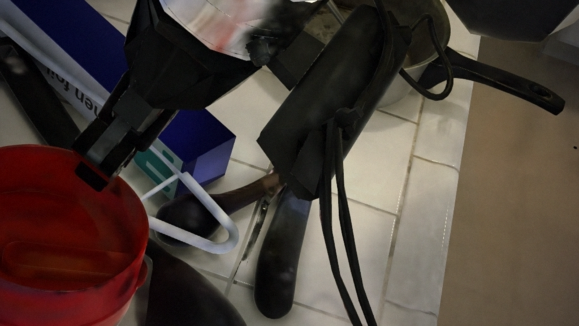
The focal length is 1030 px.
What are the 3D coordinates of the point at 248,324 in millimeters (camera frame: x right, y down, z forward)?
(-27, 107, 683)

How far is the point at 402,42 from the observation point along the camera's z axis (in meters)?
0.591

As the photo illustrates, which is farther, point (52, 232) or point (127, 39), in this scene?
point (52, 232)

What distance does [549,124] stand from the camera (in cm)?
242.1

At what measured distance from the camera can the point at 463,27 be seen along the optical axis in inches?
38.54

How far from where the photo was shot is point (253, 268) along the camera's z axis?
0.717 metres

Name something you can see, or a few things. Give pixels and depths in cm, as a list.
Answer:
- black utensil (288, 221): 73.7 cm
- white rack (210, 247): 68.1 cm

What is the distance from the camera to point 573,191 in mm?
2276

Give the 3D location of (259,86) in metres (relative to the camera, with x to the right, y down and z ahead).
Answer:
(-0.025, -0.063, 0.849)

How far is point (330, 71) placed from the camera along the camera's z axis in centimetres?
53.4

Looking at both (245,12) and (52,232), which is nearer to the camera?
(245,12)

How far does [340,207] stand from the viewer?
49.1 centimetres

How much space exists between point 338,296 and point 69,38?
0.903 feet

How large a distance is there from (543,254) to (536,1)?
67.04 inches

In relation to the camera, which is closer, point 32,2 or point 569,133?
point 32,2

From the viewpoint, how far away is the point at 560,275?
2.087 meters

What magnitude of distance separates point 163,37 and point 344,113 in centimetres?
10.1

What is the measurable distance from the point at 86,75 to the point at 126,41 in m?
0.220
